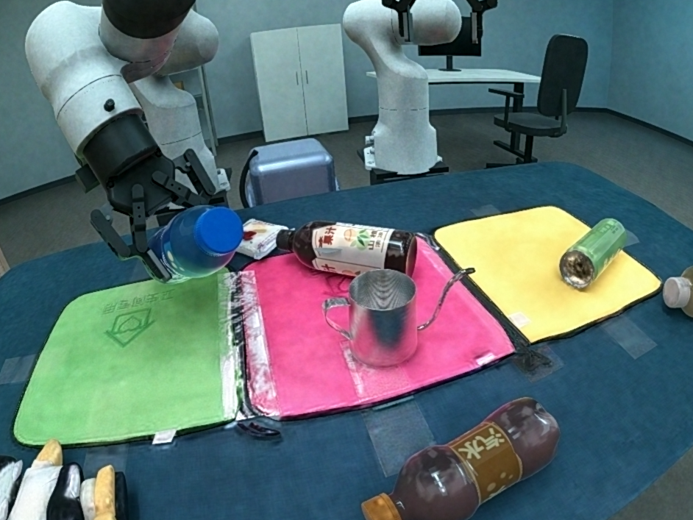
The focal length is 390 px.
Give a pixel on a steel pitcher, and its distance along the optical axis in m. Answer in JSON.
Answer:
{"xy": [383, 331], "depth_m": 0.353}

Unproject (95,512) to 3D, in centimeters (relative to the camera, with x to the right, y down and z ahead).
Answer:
(-19.8, 20.0, 21.6)

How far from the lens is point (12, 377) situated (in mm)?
370

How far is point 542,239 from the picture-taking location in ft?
1.866

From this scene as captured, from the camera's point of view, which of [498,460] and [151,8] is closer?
[498,460]

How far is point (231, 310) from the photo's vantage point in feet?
1.552

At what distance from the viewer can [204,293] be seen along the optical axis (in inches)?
20.00

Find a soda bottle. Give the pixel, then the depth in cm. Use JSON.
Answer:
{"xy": [519, 432], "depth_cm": 24.0}

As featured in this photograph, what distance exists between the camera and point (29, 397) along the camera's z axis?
1.123ft

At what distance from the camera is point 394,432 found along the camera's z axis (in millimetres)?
318

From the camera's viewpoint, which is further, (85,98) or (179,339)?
(179,339)

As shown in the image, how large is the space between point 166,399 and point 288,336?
6.00 inches

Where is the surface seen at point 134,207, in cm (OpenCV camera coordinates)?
(-21.1, -5.2, 34.7)

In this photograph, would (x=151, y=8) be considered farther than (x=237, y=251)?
No

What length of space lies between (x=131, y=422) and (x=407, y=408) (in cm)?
27.5

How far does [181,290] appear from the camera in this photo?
519 millimetres

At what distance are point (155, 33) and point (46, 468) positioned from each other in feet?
1.367

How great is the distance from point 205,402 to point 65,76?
1.188 feet

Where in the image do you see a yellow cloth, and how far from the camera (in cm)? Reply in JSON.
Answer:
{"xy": [524, 282], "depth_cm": 48.1}

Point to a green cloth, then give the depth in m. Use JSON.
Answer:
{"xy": [90, 378], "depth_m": 0.375}

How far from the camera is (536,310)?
1.419 ft

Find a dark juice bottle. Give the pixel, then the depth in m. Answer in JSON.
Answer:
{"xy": [367, 255], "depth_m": 0.469}
